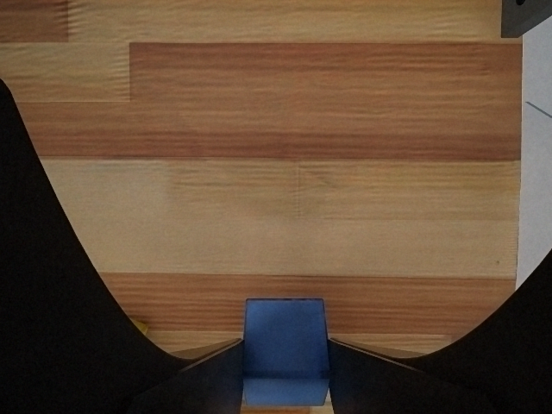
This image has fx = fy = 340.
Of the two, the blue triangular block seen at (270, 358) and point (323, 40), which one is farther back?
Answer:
point (323, 40)
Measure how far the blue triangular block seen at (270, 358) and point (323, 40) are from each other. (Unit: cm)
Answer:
15.1
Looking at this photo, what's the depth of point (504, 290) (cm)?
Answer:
17.9
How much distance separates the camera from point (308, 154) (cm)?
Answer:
17.8
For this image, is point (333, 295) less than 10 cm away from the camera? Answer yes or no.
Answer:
No.
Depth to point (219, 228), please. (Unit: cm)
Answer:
18.1
